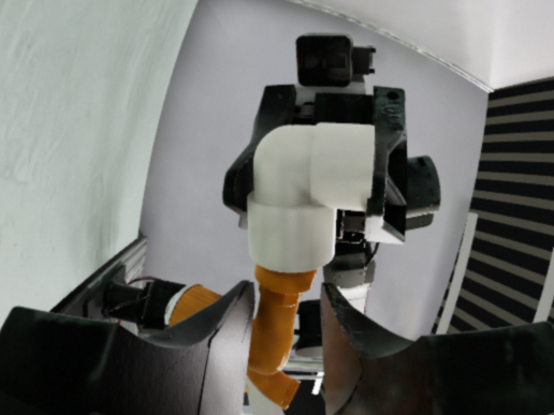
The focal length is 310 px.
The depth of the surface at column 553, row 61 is 21 in.
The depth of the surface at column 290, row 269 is 4 in.
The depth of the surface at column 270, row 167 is 4 in.
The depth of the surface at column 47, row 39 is 7 in.
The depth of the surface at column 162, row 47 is 20 in.
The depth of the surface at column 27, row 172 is 8 in.
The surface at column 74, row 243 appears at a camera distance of 13 in.
